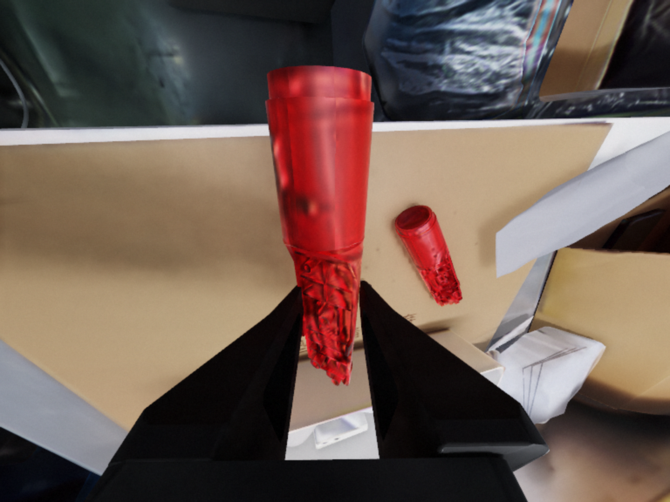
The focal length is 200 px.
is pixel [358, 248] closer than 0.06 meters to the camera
no

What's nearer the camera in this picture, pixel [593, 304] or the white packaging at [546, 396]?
pixel [593, 304]

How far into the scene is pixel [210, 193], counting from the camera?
0.143 meters

